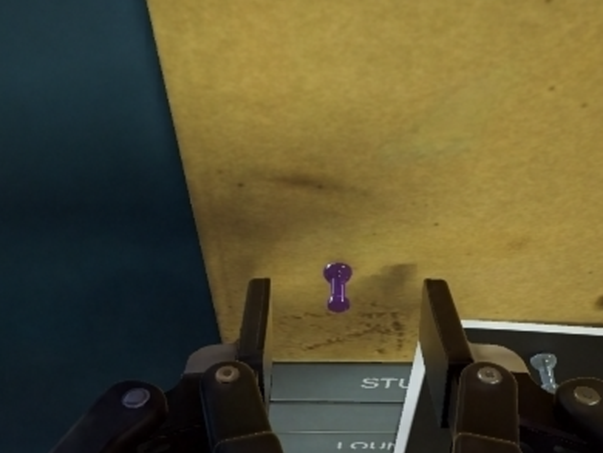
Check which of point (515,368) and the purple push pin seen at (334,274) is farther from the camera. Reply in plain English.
That would be the purple push pin seen at (334,274).
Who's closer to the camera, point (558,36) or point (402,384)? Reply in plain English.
The closer one is point (558,36).
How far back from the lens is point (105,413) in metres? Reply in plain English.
About 0.126 m from the camera.
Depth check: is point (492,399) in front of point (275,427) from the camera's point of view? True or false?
True.
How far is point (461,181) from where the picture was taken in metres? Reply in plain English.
It's roughly 0.161 m from the lens.
